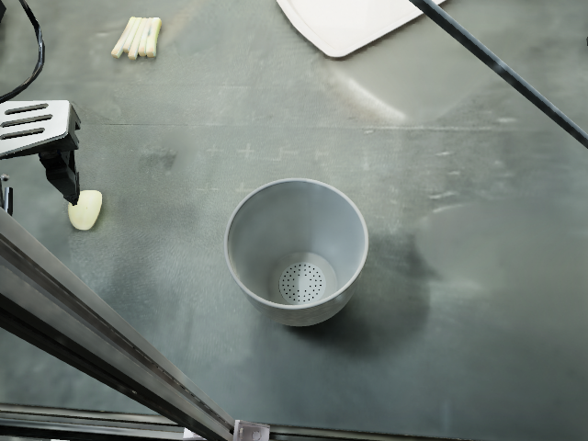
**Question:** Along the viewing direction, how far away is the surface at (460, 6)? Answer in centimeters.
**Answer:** 74.7 cm

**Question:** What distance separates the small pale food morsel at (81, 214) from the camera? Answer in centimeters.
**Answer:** 63.6 cm

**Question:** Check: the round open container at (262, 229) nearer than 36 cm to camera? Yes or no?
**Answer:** no

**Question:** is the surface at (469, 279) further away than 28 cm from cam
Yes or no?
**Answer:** yes

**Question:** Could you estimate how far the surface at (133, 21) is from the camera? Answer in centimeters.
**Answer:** 75.9 cm

